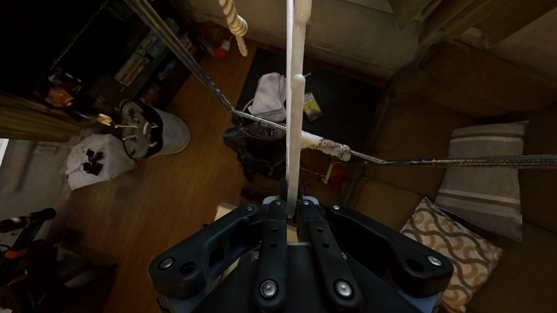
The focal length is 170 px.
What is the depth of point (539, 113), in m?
0.901
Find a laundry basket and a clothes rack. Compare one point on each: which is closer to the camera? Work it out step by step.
Laundry basket: pixel (151, 138), depth ≈ 120.5 cm
Clothes rack: pixel (549, 162), depth ≈ 27.0 cm
Compare the depths: 27.0 < 120.5
Closer: clothes rack
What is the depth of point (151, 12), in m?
0.259
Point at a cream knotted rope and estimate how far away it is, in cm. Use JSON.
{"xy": [236, 29], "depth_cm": 18.7}
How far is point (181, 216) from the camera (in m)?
1.574
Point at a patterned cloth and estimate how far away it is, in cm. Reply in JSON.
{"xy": [340, 149], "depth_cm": 70.9}
